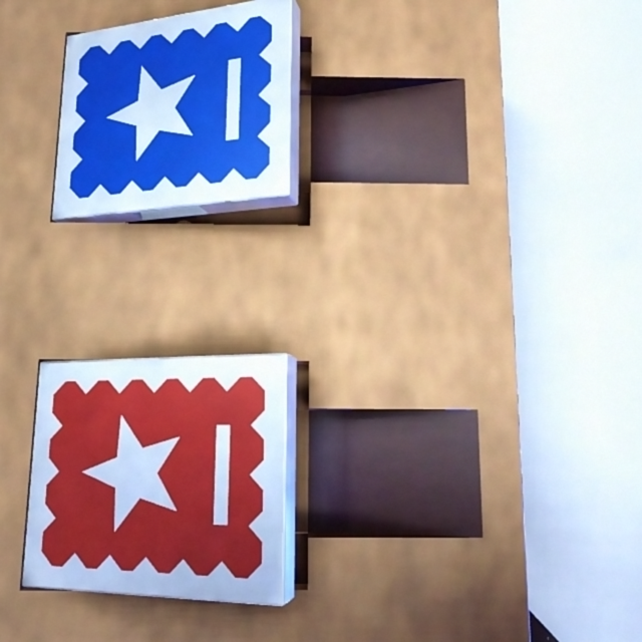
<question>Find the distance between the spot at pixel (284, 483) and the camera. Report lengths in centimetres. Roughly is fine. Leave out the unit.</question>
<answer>7</answer>
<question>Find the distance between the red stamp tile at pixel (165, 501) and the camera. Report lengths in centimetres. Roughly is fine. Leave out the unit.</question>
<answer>7</answer>
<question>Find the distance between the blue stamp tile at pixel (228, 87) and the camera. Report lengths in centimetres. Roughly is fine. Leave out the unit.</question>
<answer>8</answer>
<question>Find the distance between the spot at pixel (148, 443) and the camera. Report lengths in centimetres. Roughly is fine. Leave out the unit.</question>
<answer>7</answer>
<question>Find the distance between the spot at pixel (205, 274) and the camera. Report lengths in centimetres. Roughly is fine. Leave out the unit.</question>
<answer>8</answer>
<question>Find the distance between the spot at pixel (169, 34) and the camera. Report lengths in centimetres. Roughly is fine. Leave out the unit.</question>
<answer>8</answer>
